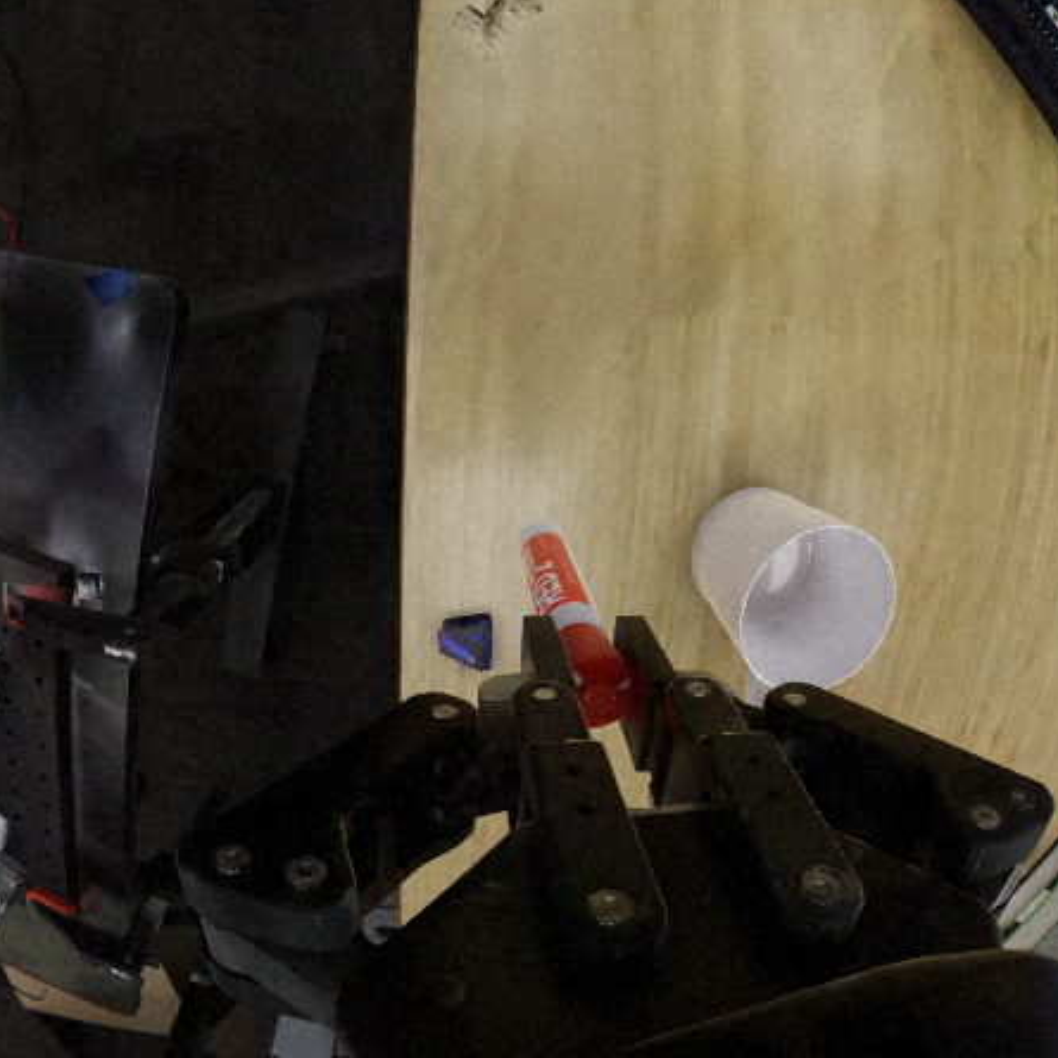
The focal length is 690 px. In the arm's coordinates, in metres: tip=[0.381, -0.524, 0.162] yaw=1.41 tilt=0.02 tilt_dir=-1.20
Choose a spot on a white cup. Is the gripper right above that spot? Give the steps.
White cup: pixel (771, 602)
Going straight down, the gripper lands at: (550, 544)
Gap right in the picture ≈ 0.122 m
Gap up in the picture ≈ -0.048 m
Picture right, in the arm's axes = (cos(yaw), sin(yaw)) = (cos(1.41), sin(1.41)) = (0.160, 0.987)
Picture up, in the arm's axes = (-sin(yaw), cos(yaw)) = (-0.987, 0.160)
Move = gap right × picture right + gap up × picture up = 0.122 × (0.160, 0.987) + (-0.048) × (-0.987, 0.160) = (0.067, 0.113) m
Target = tip + move = (0.381, -0.524) + (0.067, 0.113) = (0.448, -0.411) m
Distance to move = √(0.067² + 0.113²) = 0.131 m
Lined up (within 0.02 m)? 0.131 ≥ 0.02, so no
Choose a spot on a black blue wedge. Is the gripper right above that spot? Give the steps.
Black blue wedge: pixel (469, 633)
Going straight down, the gripper lands at: (550, 544)
Gap right in the picture ≈ -0.030 m
Gap up in the picture ≈ -0.066 m
Picture right, in the arm's axes = (cos(yaw), sin(yaw)) = (cos(1.41), sin(1.41)) = (0.160, 0.987)
Picture up, in the arm's axes = (-sin(yaw), cos(yaw)) = (-0.987, 0.160)
Move = gap right × picture right + gap up × picture up = -0.030 × (0.160, 0.987) + (-0.066) × (-0.987, 0.160) = (0.060, -0.040) m
Target = tip + move = (0.381, -0.524) + (0.060, -0.040) = (0.441, -0.564) m
Distance to move = √(0.060² + (-0.040)²) = 0.072 m
Lined up (within 0.02 m)? 0.072 ≥ 0.02, so no
